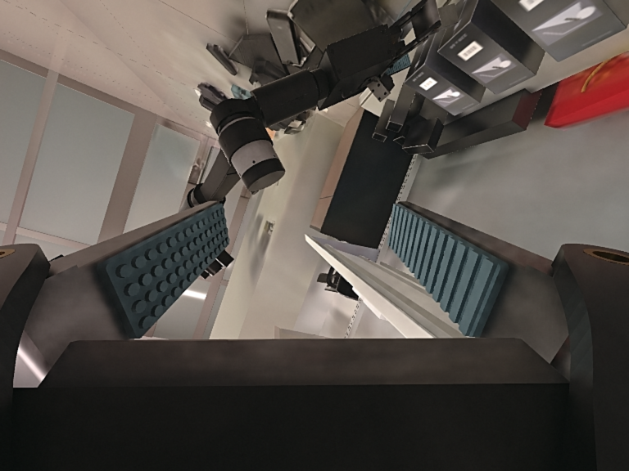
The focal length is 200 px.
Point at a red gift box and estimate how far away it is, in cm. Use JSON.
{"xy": [611, 86], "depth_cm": 40.8}
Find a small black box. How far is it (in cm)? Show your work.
Position in the image: (427, 141)
Edge pixels: (408, 130), (438, 141)
Apparent size = √((438 - 408)² + (141 - 130)²) = 32 px
Actual size ≈ 10.4 cm
Distance from the camera = focal length × actual size / apparent size = 200 × 10.4 / 32 = 65.0 cm
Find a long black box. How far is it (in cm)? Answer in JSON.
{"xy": [485, 125], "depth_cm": 60.7}
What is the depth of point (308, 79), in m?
0.266
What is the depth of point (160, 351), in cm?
2.2
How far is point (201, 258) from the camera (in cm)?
7.9
